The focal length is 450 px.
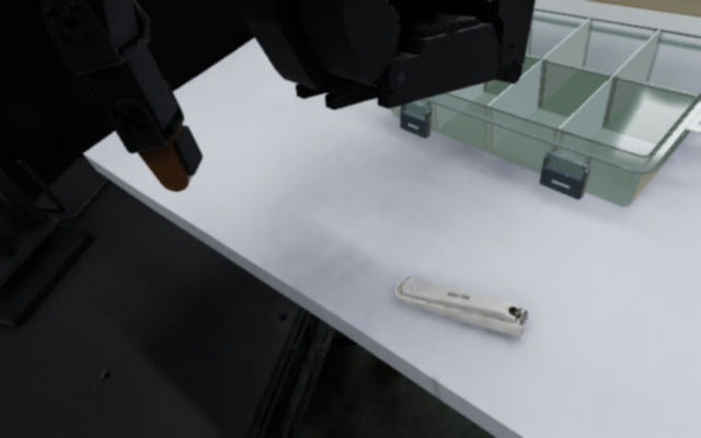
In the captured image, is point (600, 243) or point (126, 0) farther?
point (600, 243)

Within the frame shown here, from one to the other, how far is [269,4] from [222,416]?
46.0cm

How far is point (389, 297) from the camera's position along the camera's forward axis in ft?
0.841

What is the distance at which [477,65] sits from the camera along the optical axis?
0.155 metres

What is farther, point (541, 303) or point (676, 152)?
point (676, 152)

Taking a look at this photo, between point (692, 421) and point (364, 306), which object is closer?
point (692, 421)

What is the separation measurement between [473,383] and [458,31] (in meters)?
0.156

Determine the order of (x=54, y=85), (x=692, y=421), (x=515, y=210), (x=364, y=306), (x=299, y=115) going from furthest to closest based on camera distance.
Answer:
(x=54, y=85)
(x=299, y=115)
(x=515, y=210)
(x=364, y=306)
(x=692, y=421)

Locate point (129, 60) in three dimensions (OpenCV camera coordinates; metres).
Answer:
(-0.100, -0.072, 0.207)

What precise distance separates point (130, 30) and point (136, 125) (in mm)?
45

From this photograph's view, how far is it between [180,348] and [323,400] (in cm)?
41.9

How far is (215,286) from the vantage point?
61.3 centimetres

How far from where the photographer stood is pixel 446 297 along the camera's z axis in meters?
0.235

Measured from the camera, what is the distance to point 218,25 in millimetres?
1395

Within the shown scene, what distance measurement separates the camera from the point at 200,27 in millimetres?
1341

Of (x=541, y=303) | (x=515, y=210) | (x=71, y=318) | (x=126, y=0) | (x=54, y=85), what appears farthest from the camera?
(x=54, y=85)

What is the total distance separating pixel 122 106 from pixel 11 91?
3.842 feet

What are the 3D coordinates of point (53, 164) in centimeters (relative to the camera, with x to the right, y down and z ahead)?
(-80.1, -14.6, 122.5)

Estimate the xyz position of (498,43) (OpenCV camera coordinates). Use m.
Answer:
(0.052, -0.061, 0.158)

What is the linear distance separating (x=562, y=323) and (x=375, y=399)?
2.339ft

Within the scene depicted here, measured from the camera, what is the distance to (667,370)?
0.660 feet

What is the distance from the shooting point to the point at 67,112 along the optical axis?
119.2 centimetres

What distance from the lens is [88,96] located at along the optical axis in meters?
1.215
